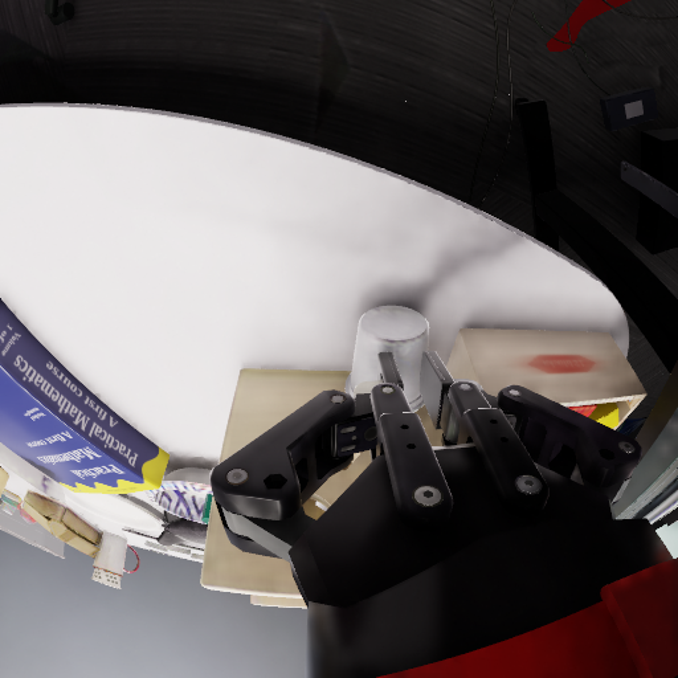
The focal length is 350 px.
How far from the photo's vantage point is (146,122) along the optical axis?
12.0 cm

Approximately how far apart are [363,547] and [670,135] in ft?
3.893

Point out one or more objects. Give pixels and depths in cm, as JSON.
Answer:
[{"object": "brown package", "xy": [37, 506], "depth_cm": 52.5}]

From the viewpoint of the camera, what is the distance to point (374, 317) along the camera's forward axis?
0.186 metres

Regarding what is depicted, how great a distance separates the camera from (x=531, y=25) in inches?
20.84

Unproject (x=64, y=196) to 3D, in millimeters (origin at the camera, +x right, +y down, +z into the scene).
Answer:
(-149, -77, 138)

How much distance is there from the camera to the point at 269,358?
0.738 feet

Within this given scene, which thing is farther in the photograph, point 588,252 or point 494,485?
point 588,252

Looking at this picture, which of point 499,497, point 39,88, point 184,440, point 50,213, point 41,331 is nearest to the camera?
point 499,497

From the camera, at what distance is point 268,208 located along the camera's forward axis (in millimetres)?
155

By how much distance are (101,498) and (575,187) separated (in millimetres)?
1408

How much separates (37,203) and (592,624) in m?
0.254

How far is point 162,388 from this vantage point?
0.249 m

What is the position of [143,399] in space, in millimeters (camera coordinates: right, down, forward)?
(-163, 50, 260)

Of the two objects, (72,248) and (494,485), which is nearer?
(494,485)

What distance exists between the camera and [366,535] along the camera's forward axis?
0.067 meters

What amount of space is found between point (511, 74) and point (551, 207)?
36.0 cm

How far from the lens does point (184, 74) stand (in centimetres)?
64.4
